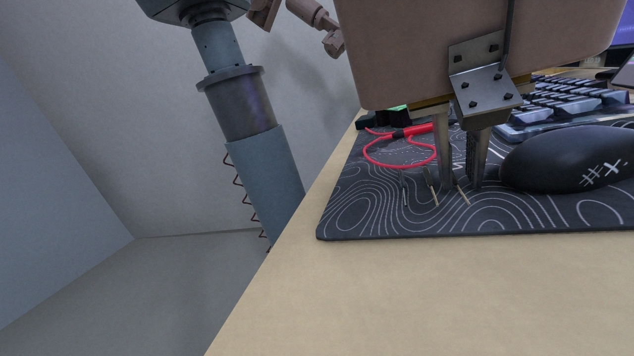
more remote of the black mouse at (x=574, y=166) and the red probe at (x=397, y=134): red probe
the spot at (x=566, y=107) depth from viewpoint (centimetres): 24.5
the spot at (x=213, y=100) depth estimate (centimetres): 55.5
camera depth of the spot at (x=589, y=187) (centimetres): 16.2
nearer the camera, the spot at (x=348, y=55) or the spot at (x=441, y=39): spot at (x=441, y=39)
